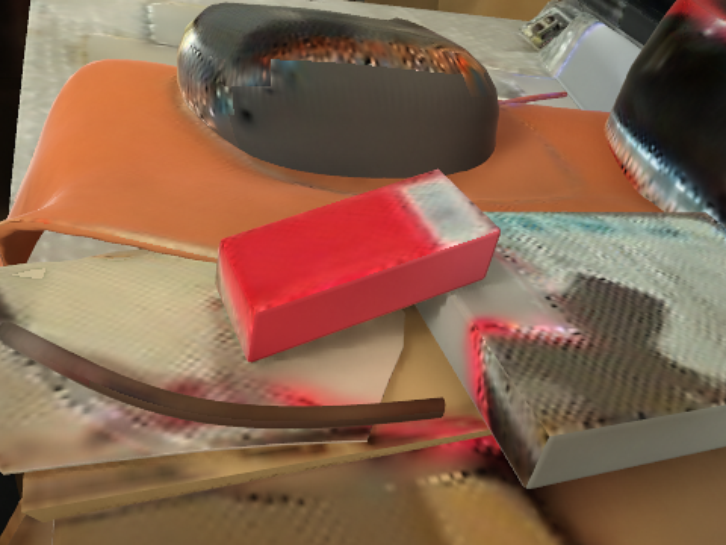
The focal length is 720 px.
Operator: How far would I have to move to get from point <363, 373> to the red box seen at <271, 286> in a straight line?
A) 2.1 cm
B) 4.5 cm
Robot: A
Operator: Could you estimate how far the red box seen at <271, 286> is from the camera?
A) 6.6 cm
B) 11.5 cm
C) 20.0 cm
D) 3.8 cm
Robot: B
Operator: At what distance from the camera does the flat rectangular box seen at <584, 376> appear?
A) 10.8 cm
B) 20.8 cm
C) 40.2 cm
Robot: A
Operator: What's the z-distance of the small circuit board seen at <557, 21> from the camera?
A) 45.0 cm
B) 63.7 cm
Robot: B
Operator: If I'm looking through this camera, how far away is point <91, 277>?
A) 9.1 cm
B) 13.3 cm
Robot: B
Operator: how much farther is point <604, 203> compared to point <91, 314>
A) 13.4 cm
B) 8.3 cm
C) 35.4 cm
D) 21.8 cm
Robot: B
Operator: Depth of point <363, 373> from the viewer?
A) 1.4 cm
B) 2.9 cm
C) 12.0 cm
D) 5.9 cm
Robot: C
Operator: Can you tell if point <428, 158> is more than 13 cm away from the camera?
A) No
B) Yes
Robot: B
